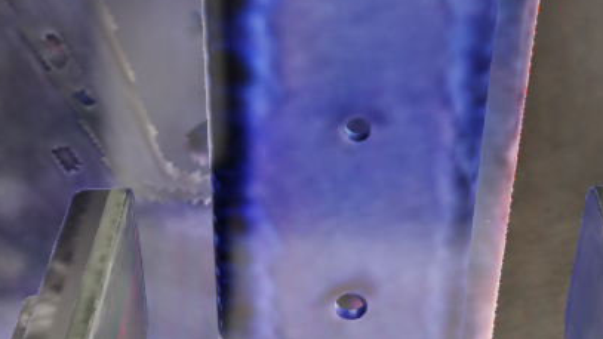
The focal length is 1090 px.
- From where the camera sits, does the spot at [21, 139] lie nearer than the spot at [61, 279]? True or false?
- false
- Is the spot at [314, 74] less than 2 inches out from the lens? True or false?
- false
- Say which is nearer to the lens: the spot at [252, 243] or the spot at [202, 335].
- the spot at [252, 243]
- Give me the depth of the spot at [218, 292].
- 4.3 inches
